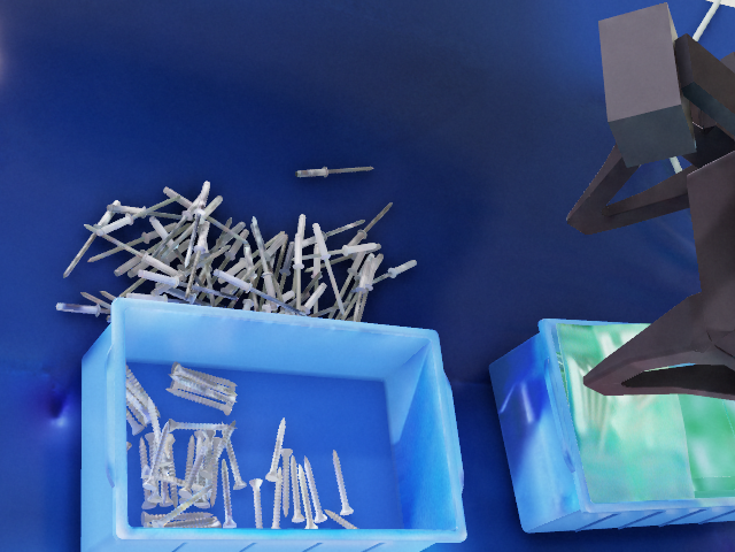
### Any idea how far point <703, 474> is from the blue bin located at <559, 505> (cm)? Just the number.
8.8

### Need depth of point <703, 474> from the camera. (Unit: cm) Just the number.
55.4

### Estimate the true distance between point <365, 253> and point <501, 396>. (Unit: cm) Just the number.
9.8

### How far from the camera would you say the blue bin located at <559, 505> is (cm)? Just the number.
51.4

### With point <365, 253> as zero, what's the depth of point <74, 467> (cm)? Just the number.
-11.1

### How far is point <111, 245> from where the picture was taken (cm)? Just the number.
50.2

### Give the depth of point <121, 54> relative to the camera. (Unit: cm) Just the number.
55.0

